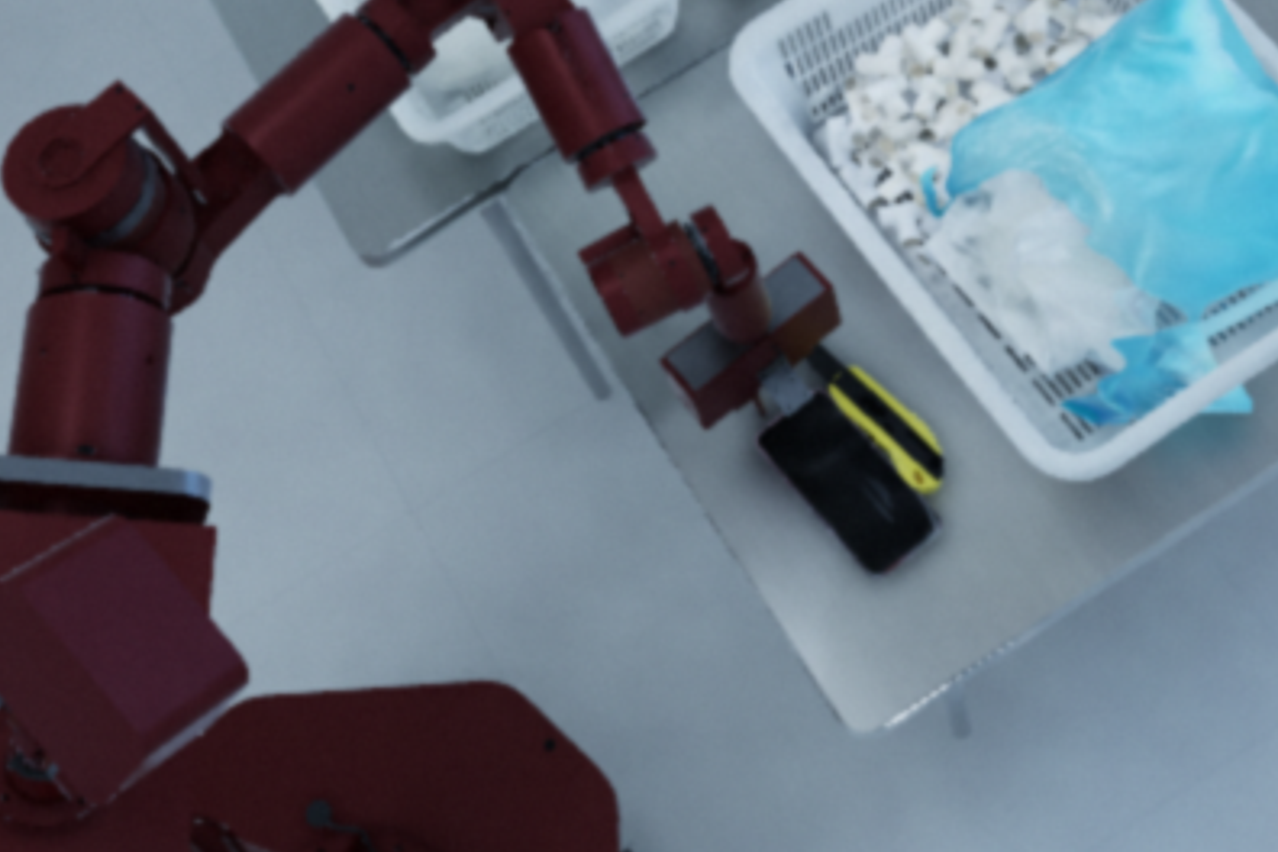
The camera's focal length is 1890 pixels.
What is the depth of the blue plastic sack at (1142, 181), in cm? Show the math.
Real size ≈ 23.9 cm
Edge pixels: (1060, 68), (1241, 319)
Size in the image = √((1241 − 1060)² + (319 − 68)²) = 309 px
Depth = focal length × real size ÷ size in the image = 1890 × 23.9 ÷ 309 = 146.2 cm
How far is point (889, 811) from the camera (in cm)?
218.6
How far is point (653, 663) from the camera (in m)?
2.308
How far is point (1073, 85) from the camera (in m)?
1.469
